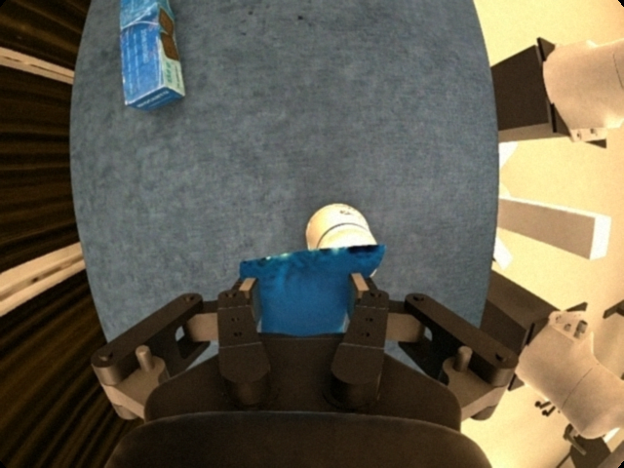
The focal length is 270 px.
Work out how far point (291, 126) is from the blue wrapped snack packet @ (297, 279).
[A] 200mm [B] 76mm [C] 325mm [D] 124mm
A
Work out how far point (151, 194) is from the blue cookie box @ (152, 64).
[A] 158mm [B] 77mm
A
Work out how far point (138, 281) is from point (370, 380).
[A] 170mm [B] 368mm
B
